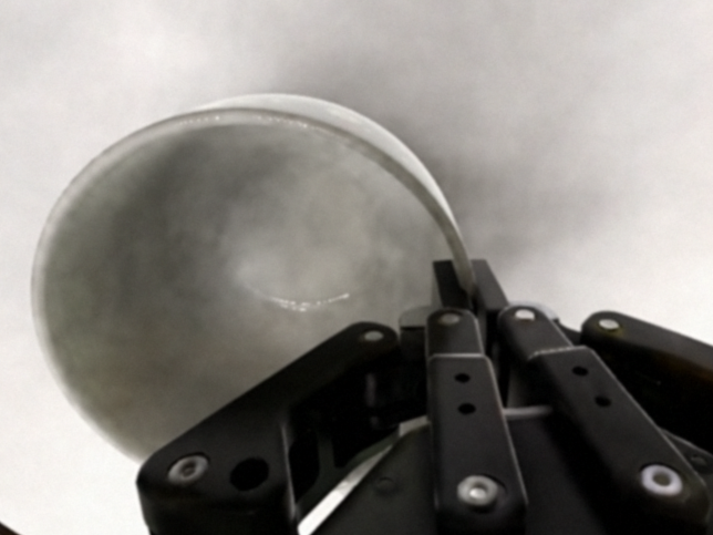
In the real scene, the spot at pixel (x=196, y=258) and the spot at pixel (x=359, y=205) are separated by 68 millimeters, point to point.
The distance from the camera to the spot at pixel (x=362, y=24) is 231 millimeters.
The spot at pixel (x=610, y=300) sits 283 millimeters from the camera.
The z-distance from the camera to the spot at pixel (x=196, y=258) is 228 millimeters.
